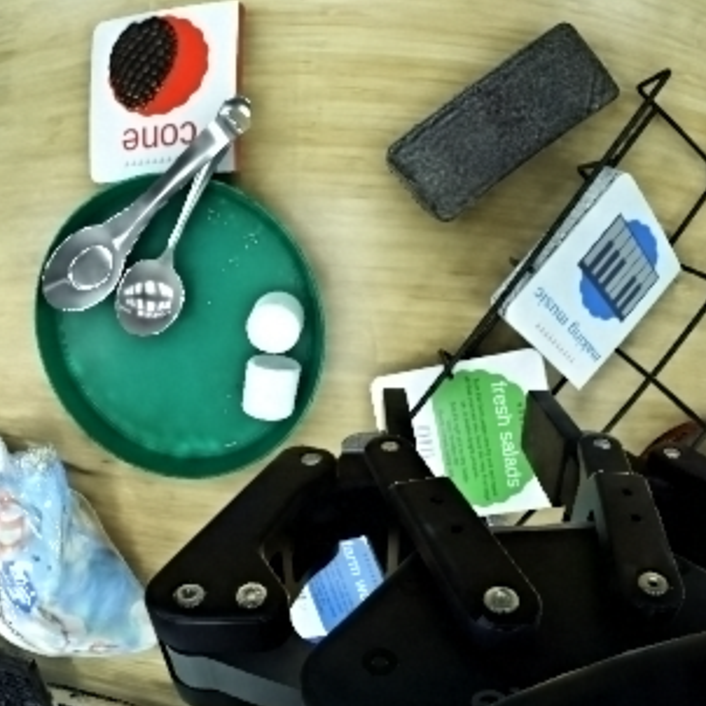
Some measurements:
Q1. Quick one: depth of the surface at (146, 536) in centimeters? Answer in a sentence.
A1. Its depth is about 36.1 cm.

Q2. Is the surface at (211, 316) or the dark grey block at (499, 136) the nearer one? Reply in plain English.
A2. The dark grey block at (499, 136), by the look of it.

Q3. Answer this for the image: the silver utensil at (97, 270) closer to the camera than the surface at (286, 513)? Return a boolean.
A3. False

Q4. How far is the white board book at (615, 286) from where the picture was taken in centimeters? Tell me briefly.
A4. Close to 26.2 cm.

Q5. How far does the silver utensil at (97, 270) sit from the white board book at (615, 286) in centimeters? Tell me briefly.
A5. Around 29.9 cm, point to point.

Q6. What's the camera's distance to the surface at (447, 669) in centimeters? Tell me briefly.
A6. 6.3 cm.

Q7. How far away from the viewer does the surface at (113, 197) sit in centimeters? Answer in a sentence.
A7. I'd say 27.7 cm.

Q8. Tell me the distance from the viewpoint to the surface at (326, 580). [centimeters] Tell me briefly.
A8. 32.1 cm or so.

